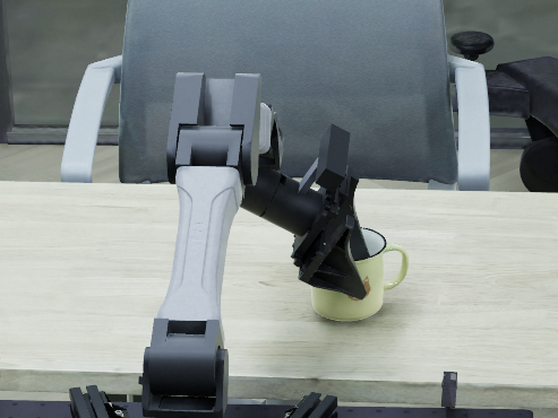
Please report the distance between the lens and the point at [306, 249].
Answer: 341 cm.
camera to the point at [268, 252] distance pls
Answer: 368 cm.
How far back from the lens is the point at [162, 273]?
Answer: 364 cm.
Please tell me the depth of the point at [255, 397] as seen from the camera.
Answer: 340 cm.
the camera and the point at [186, 189] less than 490 cm apart? True or false?
Answer: True.
Give the depth of the point at [320, 60] relative to the camera.
Answer: 428 cm.
Judging from the image, how far is the point at [162, 273] from the point at [268, 252]?
Answer: 14 cm.
Camera distance of the point at [366, 302]?
Answer: 349 cm.
